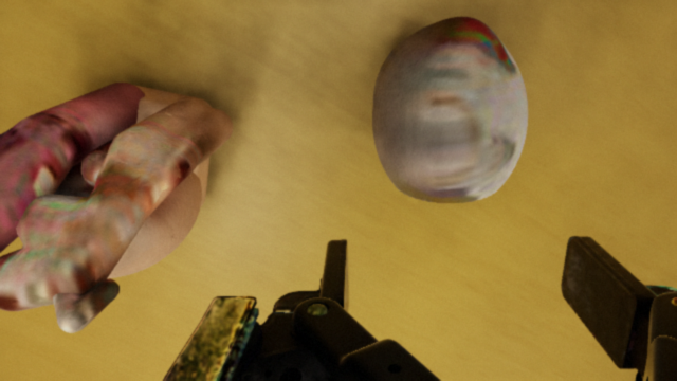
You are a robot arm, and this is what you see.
The range from the camera to pixel (397, 294) is 31 cm.
The whitish rounded toy at (477, 104) has a depth from the camera of 17 cm.
In the real scene, the whitish rounded toy at (477, 104) and pixel (440, 370) are separated by 23 cm, point to point.
Looking through the camera, pixel (313, 206) is about 29 cm away.
Measured from the camera, pixel (273, 206) is 29 cm away.
From the viewpoint of this photo, pixel (510, 139) is 18 cm away.
Pixel (319, 10) sits 24 cm from the camera.
The depth of pixel (440, 370) is 33 cm.
